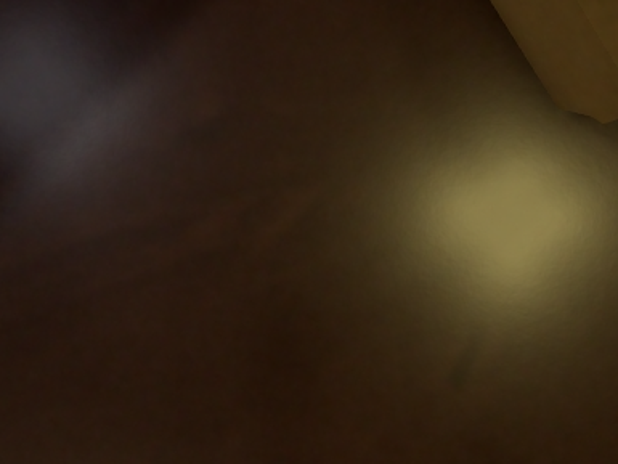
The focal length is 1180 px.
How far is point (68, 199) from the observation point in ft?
1.42

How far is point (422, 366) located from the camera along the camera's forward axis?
431mm

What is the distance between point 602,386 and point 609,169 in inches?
3.09

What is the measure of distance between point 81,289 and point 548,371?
6.82 inches

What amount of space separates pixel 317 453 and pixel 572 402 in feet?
0.31

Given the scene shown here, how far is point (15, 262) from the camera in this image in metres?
0.43

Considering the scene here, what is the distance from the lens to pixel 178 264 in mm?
431

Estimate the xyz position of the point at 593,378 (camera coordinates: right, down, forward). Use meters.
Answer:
(0.103, 0.053, 0.431)

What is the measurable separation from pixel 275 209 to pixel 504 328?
94 mm

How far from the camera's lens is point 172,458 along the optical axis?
0.43 meters

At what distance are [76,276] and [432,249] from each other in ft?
0.43

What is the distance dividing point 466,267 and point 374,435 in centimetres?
7.0

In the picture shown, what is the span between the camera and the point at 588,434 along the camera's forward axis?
431 mm

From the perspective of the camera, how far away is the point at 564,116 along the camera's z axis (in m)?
0.43

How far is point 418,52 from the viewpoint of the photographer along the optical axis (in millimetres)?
429

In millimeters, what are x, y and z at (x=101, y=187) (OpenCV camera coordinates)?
(-76, -17, 431)

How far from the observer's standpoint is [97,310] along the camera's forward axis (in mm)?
432

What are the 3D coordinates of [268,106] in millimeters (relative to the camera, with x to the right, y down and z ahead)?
(-15, -46, 430)
